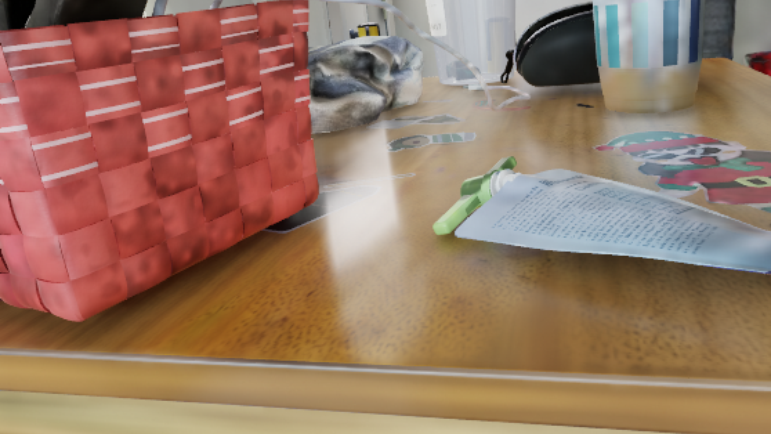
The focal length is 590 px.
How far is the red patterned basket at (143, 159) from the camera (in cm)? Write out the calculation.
Actual size ≈ 8.8 cm
Opposite edges: (147, 16), (161, 281)
Size in pixels = √((161 − 147)² + (281 − 16)²) = 265 px
Depth = focal length × actual size / size in pixels = 590 × 8.8 / 265 = 19.6 cm
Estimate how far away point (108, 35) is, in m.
0.18
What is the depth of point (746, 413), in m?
0.14
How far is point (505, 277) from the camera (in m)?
0.20
